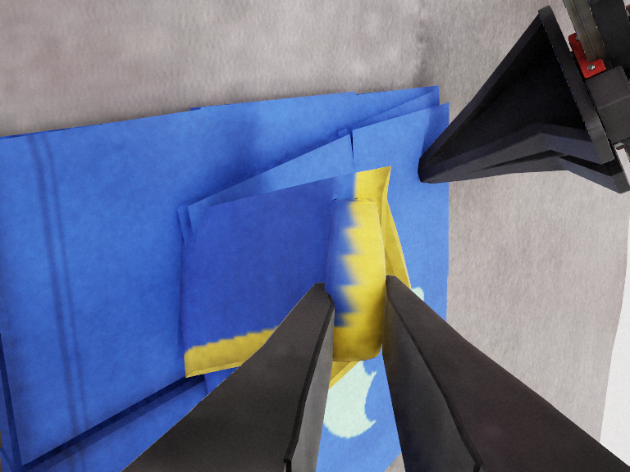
Q1. Give me the range from the camera to the point at (367, 442).
Options: 55.2 centimeters | 31.1 centimeters | 17.5 centimeters | 9.9 centimeters
A1. 31.1 centimeters

Q2. whats closer to the camera the point at (17, 139) or the point at (246, 378)
Options: the point at (17, 139) | the point at (246, 378)
A2. the point at (246, 378)

Q3. depth from camera for the point at (230, 180)
Options: 22.7 centimeters | 14.3 centimeters
A3. 22.7 centimeters

Q4. Along the viewing direction, how far away is the point at (6, 370)?
Options: 17.3 centimeters | 37.0 centimeters | 79.2 centimeters | 8.1 centimeters
A4. 17.3 centimeters

